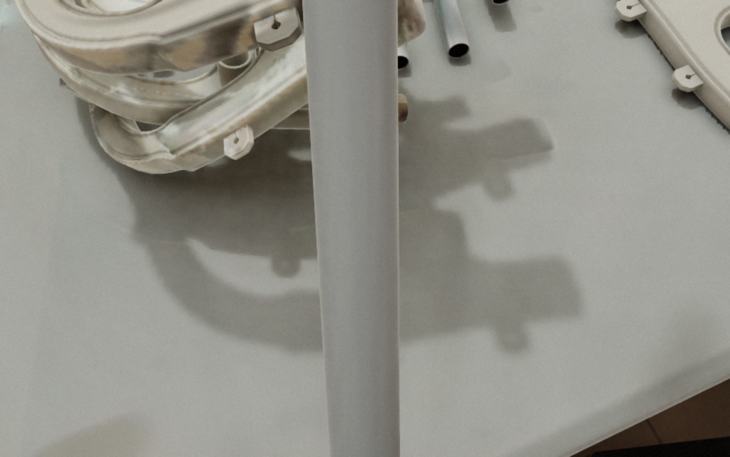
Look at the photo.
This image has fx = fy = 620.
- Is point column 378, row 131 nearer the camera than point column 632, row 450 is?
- Yep.
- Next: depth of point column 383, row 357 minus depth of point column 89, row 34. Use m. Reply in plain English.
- I'd say -0.094 metres.
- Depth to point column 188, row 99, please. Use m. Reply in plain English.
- About 0.249 metres from the camera.
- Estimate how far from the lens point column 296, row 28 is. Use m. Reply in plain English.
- Estimated at 0.160 metres.
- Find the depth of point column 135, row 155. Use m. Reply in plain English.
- Somewhere near 0.252 metres.
